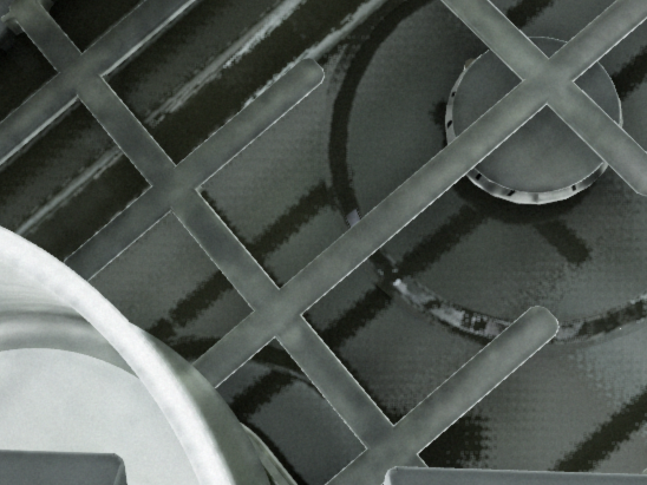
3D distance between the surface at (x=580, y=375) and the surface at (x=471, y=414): 0.039m.
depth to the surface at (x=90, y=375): 0.213m.
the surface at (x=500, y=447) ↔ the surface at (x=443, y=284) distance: 0.058m.
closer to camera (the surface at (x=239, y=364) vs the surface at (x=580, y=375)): The surface at (x=239, y=364).
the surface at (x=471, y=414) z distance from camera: 0.307m.
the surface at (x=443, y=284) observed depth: 0.311m.
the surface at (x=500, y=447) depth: 0.303m.
